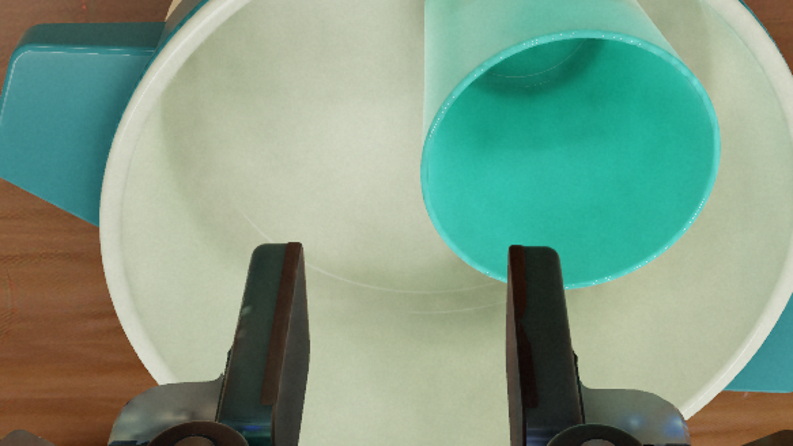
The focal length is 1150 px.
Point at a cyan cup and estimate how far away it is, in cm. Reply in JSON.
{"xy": [522, 86], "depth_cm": 24.3}
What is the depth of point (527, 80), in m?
0.242
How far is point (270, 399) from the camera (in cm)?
13.0
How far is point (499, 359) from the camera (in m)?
0.265
